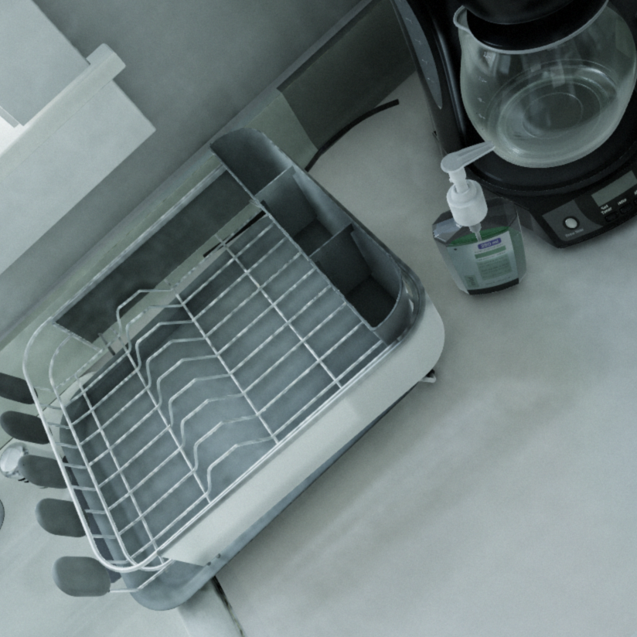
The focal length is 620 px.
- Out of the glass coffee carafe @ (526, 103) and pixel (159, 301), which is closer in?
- the glass coffee carafe @ (526, 103)
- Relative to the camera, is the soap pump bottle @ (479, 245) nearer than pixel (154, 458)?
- yep
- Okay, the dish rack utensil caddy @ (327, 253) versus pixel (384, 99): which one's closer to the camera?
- the dish rack utensil caddy @ (327, 253)
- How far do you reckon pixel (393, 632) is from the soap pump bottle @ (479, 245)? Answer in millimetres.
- 337 mm
